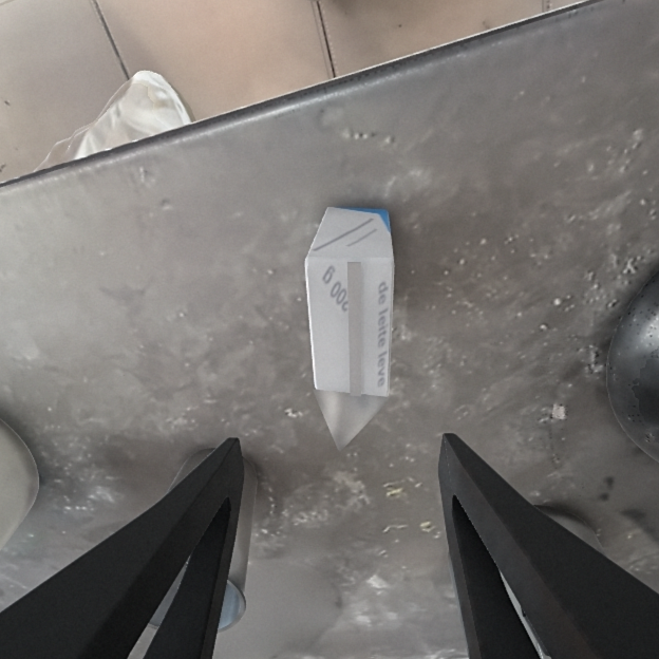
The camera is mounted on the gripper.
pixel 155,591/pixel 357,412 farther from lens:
Pixel 357,412.
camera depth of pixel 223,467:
99 millimeters.
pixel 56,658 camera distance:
50 millimeters.
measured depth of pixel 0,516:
297 millimeters.
